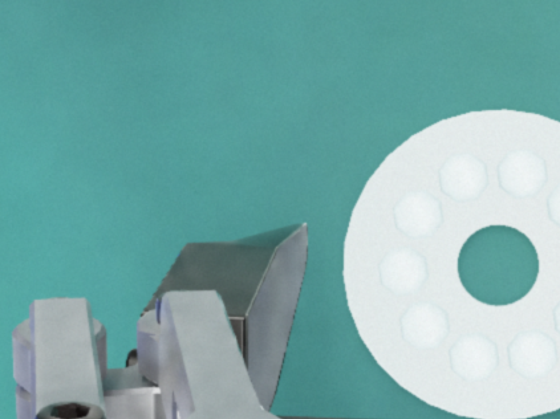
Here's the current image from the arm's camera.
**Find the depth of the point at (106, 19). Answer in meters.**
Approximately 0.297 m

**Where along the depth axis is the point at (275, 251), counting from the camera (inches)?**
Approximately 7.9 in

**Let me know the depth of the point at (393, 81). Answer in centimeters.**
Approximately 28.9 cm

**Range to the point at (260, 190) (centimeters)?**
Approximately 29.3 cm

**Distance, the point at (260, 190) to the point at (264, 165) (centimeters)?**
Approximately 0.5 cm

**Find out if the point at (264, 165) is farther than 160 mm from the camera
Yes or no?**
Yes

